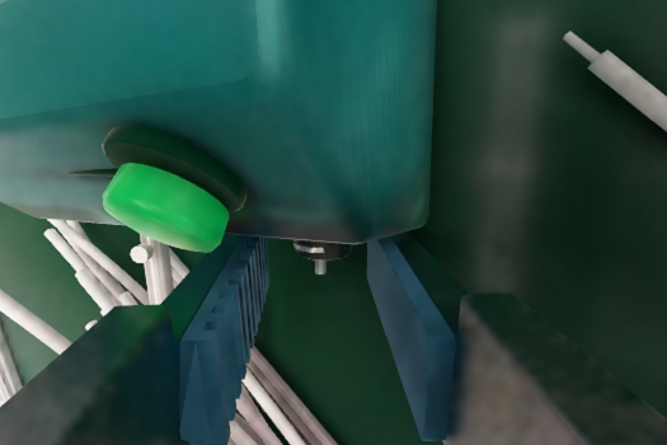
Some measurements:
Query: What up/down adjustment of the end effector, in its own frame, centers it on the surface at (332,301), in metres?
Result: It's 0.02 m down.
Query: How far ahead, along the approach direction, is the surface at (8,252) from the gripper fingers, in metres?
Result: Estimated 0.13 m.
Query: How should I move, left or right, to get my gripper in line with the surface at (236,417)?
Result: Pretty sure it's left.
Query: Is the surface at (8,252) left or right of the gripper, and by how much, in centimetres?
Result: Probably 19 cm left.
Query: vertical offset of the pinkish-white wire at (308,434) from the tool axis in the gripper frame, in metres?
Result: Move 0.07 m down.
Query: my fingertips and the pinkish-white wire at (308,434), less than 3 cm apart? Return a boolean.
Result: False
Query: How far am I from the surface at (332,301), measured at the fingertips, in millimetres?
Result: I estimate 27 mm.
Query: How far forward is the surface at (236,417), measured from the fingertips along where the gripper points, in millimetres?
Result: Roughly 16 mm.
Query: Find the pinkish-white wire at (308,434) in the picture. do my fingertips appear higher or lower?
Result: The fingertips are higher in the picture.
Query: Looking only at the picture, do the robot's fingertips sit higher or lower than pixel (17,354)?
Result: In the picture, the robot's fingertips appear higher than pixel (17,354).
